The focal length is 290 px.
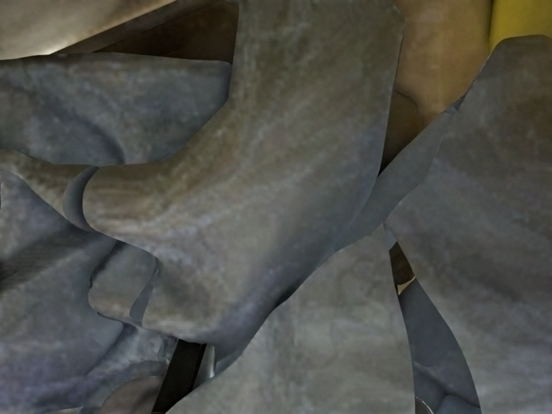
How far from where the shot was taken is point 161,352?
141mm

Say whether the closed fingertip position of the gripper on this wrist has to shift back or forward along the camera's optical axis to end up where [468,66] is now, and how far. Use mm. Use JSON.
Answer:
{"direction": "forward", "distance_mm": 40}

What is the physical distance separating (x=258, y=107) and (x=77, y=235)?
5.6cm

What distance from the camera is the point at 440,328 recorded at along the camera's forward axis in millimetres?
122

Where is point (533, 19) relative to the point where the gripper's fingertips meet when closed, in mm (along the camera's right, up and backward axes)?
(90, 98, -4)

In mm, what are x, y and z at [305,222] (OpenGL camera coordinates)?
(7, -4, -73)

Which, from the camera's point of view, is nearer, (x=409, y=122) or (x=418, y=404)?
(x=418, y=404)

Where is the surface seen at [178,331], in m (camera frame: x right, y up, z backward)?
(-0.022, -0.028, -0.066)

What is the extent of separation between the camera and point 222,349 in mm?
86

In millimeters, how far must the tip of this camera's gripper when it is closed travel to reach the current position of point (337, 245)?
39

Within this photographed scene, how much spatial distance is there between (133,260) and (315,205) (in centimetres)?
4.8

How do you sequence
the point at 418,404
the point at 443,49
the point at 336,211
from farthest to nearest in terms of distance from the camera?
the point at 443,49
the point at 336,211
the point at 418,404

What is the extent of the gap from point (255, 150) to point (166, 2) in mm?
106

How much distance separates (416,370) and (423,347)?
12 millimetres

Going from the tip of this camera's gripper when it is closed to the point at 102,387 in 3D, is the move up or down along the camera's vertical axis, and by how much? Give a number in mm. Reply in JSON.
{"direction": "down", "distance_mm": 18}

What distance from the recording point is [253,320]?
0.07 metres

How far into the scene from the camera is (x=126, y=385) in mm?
65

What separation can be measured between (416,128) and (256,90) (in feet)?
0.32

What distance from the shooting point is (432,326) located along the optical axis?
12.9 cm

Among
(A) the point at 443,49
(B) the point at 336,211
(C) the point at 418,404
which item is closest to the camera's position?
(C) the point at 418,404

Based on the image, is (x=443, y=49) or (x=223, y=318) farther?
(x=443, y=49)

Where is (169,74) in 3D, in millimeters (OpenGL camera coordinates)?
(-29, 36, -79)

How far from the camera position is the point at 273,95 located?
0.07 meters

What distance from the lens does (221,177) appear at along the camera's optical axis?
0.177ft

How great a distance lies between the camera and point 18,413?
66 millimetres

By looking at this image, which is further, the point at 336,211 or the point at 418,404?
the point at 336,211

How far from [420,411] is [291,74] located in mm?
78
